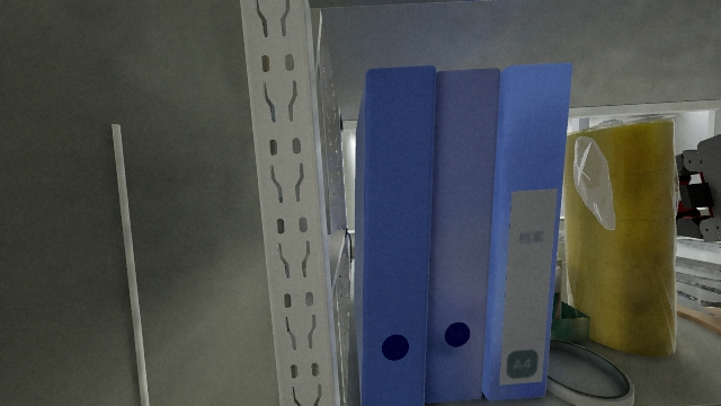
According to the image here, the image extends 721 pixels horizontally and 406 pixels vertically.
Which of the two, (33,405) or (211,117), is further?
(211,117)

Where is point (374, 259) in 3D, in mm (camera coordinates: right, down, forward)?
(12, 50, 208)

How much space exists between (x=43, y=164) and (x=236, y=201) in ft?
1.00

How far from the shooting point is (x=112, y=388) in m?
0.23

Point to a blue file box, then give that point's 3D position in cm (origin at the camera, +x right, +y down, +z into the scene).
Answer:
(398,301), at (3.4, 8.9, 21.2)

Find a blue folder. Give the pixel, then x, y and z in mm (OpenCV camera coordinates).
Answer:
(524, 190), at (149, -12, 215)

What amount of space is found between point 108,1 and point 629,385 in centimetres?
65.9

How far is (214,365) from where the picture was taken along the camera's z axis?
0.39m

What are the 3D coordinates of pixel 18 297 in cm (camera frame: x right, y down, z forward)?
(-24.9, 6.9, 17.2)

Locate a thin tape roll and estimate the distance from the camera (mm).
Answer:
(564, 395), 229 mm

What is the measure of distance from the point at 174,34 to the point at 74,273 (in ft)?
1.11

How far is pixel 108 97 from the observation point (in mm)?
246

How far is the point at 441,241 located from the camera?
8.65 inches

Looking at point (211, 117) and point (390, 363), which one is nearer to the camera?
point (390, 363)

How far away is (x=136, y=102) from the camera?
0.913 feet

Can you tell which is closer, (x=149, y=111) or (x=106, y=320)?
(x=106, y=320)

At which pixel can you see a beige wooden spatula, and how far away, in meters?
(714, 327), 0.307 meters

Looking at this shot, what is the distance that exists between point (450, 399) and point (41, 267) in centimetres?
37.2

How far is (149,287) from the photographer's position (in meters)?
0.28

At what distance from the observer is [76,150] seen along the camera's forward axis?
21.4 centimetres

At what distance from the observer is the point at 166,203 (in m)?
0.31
